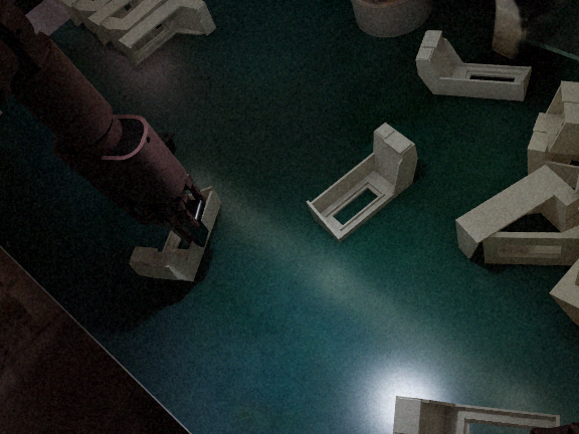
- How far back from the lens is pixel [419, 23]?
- 910 millimetres
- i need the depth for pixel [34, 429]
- 1045 millimetres
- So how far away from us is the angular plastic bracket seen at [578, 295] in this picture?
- 597 millimetres
